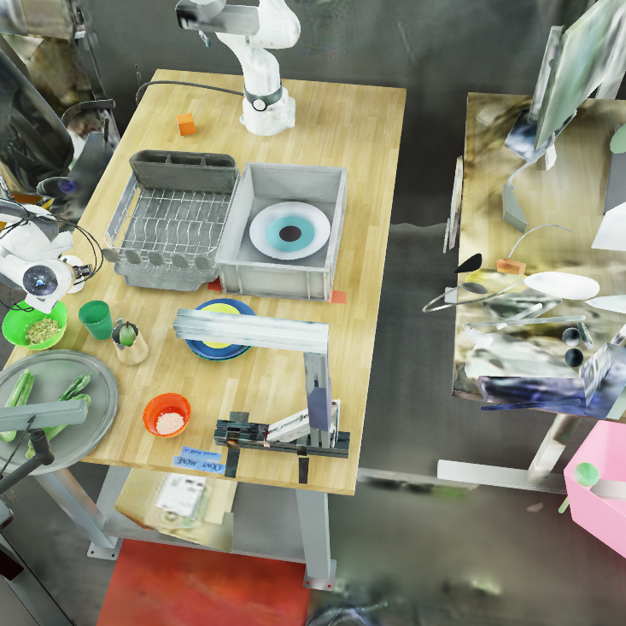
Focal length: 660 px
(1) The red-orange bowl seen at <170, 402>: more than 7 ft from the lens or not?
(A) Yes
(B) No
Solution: (B)
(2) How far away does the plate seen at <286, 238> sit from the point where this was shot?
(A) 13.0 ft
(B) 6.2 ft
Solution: (B)
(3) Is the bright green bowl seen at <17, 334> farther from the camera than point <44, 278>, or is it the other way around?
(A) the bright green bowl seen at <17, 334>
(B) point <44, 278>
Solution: (A)
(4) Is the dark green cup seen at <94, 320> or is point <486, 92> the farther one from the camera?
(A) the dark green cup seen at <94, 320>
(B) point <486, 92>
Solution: (B)
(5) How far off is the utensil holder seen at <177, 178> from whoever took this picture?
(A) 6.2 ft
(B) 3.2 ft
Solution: (A)
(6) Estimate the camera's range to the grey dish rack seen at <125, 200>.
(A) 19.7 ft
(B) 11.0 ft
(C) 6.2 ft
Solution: (C)
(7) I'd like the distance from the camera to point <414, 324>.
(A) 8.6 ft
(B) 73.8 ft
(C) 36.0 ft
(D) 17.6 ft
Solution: (A)
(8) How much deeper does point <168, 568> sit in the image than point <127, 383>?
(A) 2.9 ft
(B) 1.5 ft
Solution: (B)
